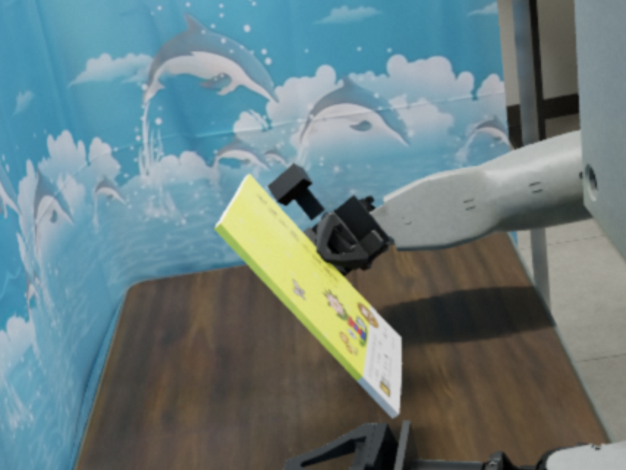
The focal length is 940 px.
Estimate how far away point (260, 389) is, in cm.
119.6
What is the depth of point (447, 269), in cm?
135.8
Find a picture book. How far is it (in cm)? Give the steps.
Position in the image: (269, 246)
Endpoints: (231, 201), (401, 382)
Size in pixels = sqrt((401 - 231)^2 + (382 - 201)^2) = 248 px
Actual size: about 24.4 cm
Distance = focal length * actual size / size in pixels = 940 * 24.4 / 248 = 92.5 cm
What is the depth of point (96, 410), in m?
1.237
